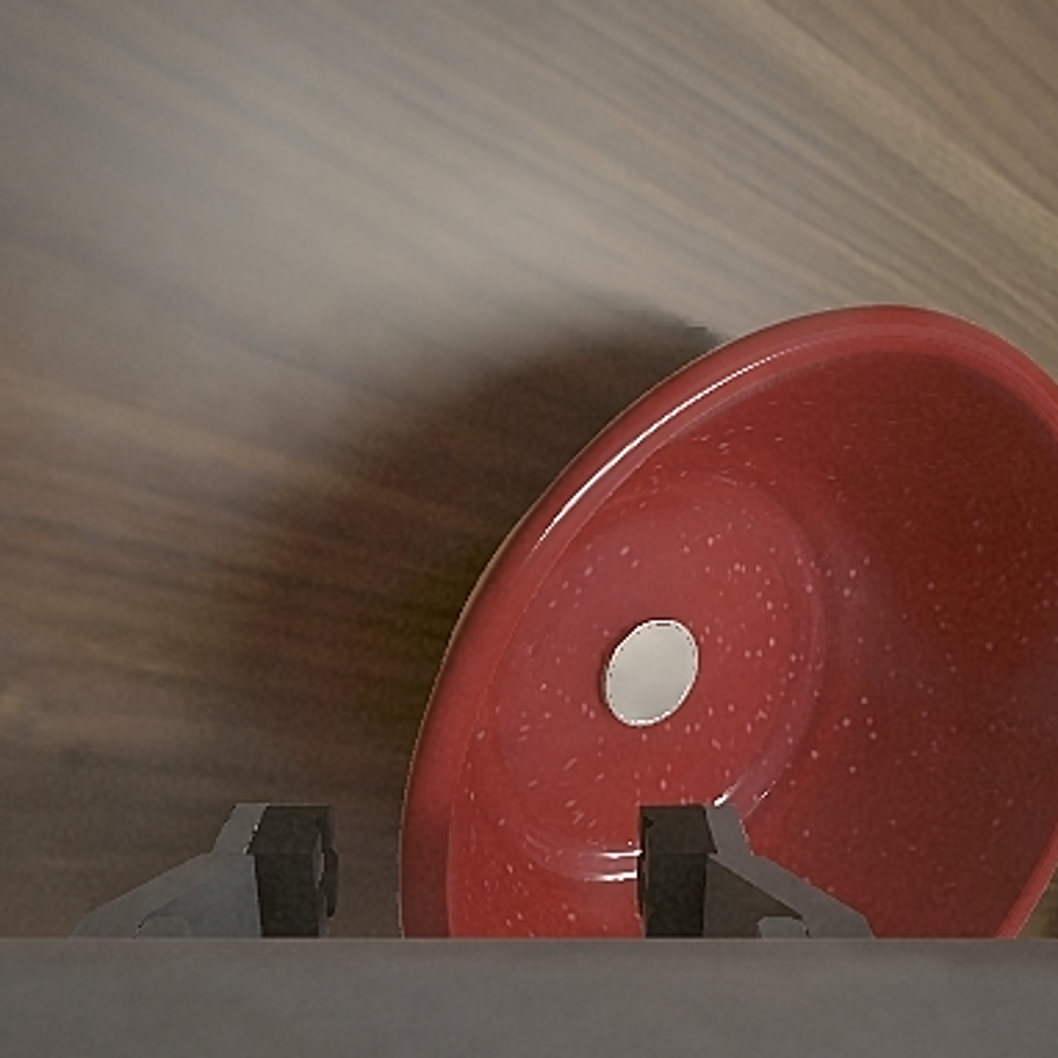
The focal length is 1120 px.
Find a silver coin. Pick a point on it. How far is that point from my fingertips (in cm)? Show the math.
Where the fingertips would meet: pixel (487, 839), depth ≈ 17.8 cm
Silver coin: pixel (655, 652), depth ≈ 23.8 cm
Forward = object depth - fingertip depth = 23.8 - 17.8 = 6.0 cm
Right of the fingertips ≈ 3.3 cm
Down from the fingertips ≈ -2.9 cm
Total distance = √(forward² + right² + down²) = √(6.0² + 3.3² + (-2.9)²) = 7.4 cm
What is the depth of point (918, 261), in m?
0.248
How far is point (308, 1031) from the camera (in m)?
0.109
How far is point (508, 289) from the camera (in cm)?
20.1
